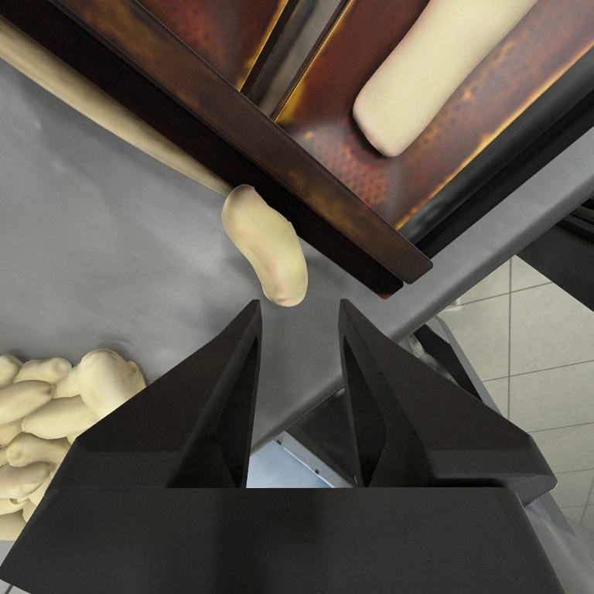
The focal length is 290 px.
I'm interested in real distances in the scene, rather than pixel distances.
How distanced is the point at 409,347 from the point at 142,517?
67.8cm

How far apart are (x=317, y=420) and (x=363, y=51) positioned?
0.672 m

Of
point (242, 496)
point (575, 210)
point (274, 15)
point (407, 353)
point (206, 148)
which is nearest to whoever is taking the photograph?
point (242, 496)

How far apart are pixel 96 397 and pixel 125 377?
0.029 meters

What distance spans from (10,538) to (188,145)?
1.514 ft

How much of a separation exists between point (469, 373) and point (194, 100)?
92.3cm

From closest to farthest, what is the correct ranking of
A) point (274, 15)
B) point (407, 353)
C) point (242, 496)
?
point (242, 496) < point (407, 353) < point (274, 15)

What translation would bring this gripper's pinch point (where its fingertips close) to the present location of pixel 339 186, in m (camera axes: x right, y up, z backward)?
(0.021, 0.063, -0.032)

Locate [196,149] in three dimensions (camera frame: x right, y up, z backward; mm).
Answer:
(-52, 77, -154)

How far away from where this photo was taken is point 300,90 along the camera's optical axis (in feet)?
0.440

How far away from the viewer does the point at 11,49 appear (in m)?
0.143

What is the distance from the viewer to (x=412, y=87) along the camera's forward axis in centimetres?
11.8

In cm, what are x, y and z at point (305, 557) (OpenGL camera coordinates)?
(0.1, -3.4, -3.8)

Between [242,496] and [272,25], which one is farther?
[272,25]

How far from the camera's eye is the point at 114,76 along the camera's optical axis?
0.138 m

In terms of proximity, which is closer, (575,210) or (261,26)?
(261,26)

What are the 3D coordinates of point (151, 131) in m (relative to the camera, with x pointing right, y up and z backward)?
(-0.078, 0.089, -0.158)

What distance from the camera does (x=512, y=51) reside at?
125mm

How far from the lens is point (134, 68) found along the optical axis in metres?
0.138

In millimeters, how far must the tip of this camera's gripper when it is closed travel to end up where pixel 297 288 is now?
71

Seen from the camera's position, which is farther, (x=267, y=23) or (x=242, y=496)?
(x=267, y=23)

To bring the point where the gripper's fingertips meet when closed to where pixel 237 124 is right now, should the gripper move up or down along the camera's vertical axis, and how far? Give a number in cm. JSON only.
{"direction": "up", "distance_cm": 8.8}

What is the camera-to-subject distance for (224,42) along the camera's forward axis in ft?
0.418

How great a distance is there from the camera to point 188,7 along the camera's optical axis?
0.122m

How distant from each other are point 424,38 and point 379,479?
0.150 meters

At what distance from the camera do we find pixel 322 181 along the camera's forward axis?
152 millimetres

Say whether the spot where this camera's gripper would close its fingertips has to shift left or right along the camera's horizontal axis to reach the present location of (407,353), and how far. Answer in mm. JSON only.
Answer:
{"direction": "right", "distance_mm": 26}
